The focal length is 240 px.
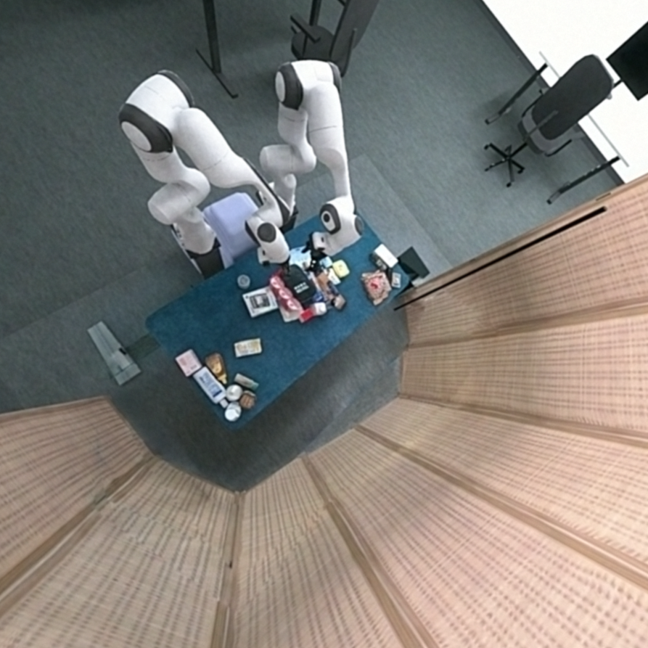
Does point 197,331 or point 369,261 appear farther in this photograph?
point 369,261

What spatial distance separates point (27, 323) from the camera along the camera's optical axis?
155.8cm

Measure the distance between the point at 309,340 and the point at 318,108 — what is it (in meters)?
0.95

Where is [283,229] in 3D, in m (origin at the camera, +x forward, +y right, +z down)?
(1.494, -0.258, -0.596)

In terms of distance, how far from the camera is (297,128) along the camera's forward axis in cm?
91.5

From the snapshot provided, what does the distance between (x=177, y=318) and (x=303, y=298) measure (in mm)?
633

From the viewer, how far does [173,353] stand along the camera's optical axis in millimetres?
1109

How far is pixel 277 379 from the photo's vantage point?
121.9cm

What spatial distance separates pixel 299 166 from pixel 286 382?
3.370 ft

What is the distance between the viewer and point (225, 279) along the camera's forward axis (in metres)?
1.24

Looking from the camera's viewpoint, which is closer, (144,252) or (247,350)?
(247,350)

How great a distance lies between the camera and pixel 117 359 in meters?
1.65

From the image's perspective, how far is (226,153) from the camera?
669 mm

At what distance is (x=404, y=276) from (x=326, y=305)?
59.6 centimetres

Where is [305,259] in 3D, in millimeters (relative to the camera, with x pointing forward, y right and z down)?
(1374, -106, -374)

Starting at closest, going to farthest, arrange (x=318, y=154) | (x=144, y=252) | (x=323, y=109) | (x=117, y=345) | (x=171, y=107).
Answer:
(x=171, y=107) < (x=323, y=109) < (x=318, y=154) < (x=117, y=345) < (x=144, y=252)

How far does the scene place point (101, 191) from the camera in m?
1.85
